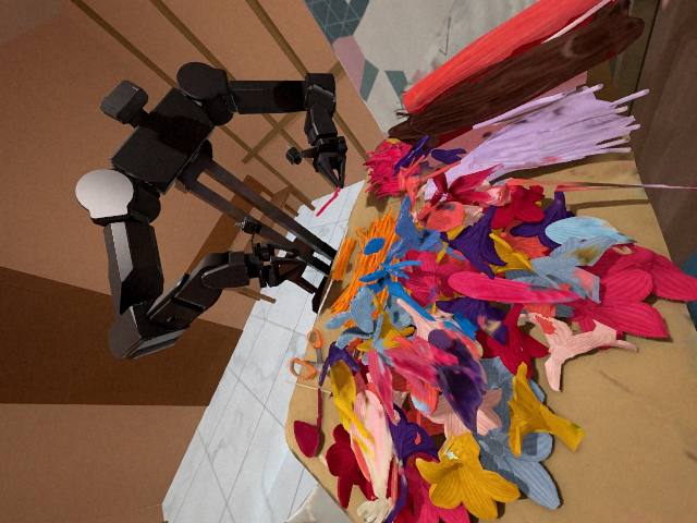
<question>Which is further into the scene, the artificial flowers located at (471, 375) or the coral flower located at (450, 215)?</question>
<answer>The coral flower</answer>
<question>How much distance separates the camera from the orange handled scissors located at (314, 366) (cm)?</question>
<answer>Approximately 51.8cm</answer>
<question>Which one is farther, camera-wise: the light blue artificial flower located at (367, 331) or the surface at (228, 99)?</question>
<answer>The surface at (228, 99)</answer>
<question>Am I right that the surface at (180, 293) is closer to the camera than the surface at (594, 220), or not?</question>
<answer>Nope</answer>
<question>What's the spatial distance between the orange handled scissors located at (314, 366) and the artificial flowers located at (471, 375) (cm)?</question>
<answer>Approximately 37.8cm</answer>
<question>What's the camera depth reading for the surface at (374, 396) (cm)?</question>
<answer>Approximately 33.2cm</answer>
